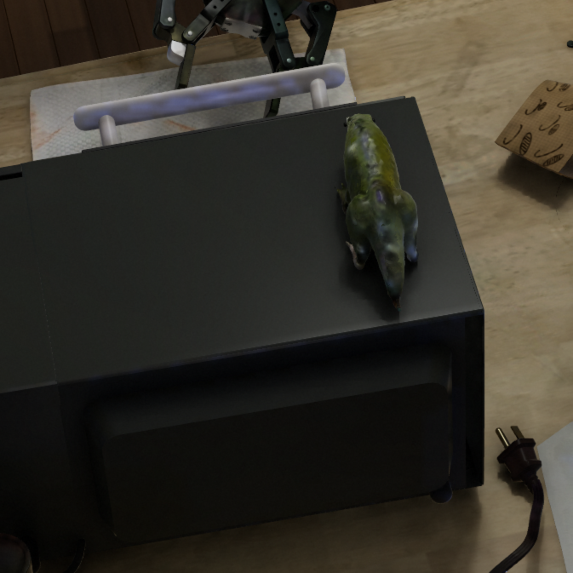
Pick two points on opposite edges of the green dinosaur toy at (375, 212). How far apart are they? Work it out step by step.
Real size ≈ 4.8 cm
Edge pixels: (345, 218), (416, 206)
Apparent size = sqrt((416 - 345)^2 + (218 - 206)^2) = 72 px
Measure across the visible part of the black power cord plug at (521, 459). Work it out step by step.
Real size ≈ 2.8 cm
Edge pixels: (498, 461), (537, 459)
Apparent size = sqrt((537 - 498)^2 + (461 - 459)^2) = 39 px
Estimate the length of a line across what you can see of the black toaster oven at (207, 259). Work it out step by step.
Real size ≈ 32.3 cm
Edge pixels: (178, 89), (253, 525)
Apparent size = sqrt((253 - 178)^2 + (525 - 89)^2) = 442 px
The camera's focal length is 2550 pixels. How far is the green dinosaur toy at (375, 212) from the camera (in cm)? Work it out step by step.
Depth = focal length * real size / apparent size = 2550 * 4.8 / 72 = 170.0 cm
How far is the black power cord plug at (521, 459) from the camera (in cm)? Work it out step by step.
Depth = focal length * real size / apparent size = 2550 * 2.8 / 39 = 183.1 cm
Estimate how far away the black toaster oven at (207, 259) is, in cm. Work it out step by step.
Depth = focal length * real size / apparent size = 2550 * 32.3 / 442 = 186.3 cm
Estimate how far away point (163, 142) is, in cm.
183.6
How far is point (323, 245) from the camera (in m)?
1.75
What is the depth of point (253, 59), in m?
2.19
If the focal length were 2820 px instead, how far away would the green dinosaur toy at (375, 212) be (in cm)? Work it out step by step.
Depth = focal length * real size / apparent size = 2820 * 4.8 / 72 = 188.0 cm
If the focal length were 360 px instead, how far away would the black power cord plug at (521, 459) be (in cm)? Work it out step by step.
Depth = focal length * real size / apparent size = 360 * 2.8 / 39 = 25.8 cm
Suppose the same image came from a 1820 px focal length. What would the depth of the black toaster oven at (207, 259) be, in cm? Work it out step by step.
Depth = focal length * real size / apparent size = 1820 * 32.3 / 442 = 133.0 cm
